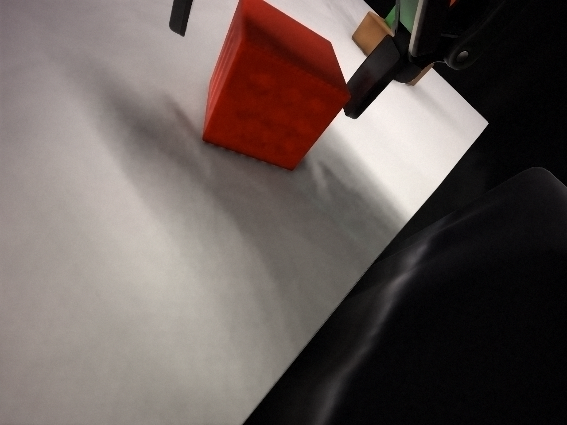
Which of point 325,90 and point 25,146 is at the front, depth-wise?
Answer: point 25,146
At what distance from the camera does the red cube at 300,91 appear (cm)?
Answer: 12.6
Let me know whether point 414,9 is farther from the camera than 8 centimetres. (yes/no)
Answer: Yes.
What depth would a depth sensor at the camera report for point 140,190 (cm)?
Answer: 11.3
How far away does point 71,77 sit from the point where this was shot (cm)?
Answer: 12.6
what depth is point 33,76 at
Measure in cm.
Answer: 11.7
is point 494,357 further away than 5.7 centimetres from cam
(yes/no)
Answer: Yes.
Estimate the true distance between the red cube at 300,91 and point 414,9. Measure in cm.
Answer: 5.4
